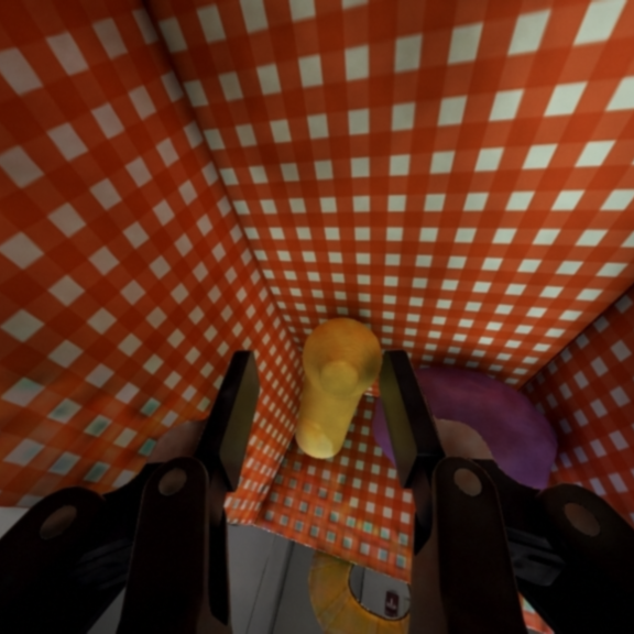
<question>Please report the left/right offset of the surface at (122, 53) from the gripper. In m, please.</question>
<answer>0.044 metres to the left</answer>
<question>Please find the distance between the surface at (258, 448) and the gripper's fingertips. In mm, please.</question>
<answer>89 millimetres</answer>
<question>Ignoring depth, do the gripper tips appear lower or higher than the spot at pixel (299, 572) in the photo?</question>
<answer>higher</answer>
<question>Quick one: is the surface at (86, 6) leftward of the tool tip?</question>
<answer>yes</answer>
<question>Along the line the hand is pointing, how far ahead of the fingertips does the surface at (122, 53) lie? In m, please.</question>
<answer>0.009 metres</answer>
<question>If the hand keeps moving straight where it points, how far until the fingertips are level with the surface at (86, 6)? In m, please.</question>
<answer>0.006 metres</answer>
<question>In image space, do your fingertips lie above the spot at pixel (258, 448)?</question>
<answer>yes</answer>
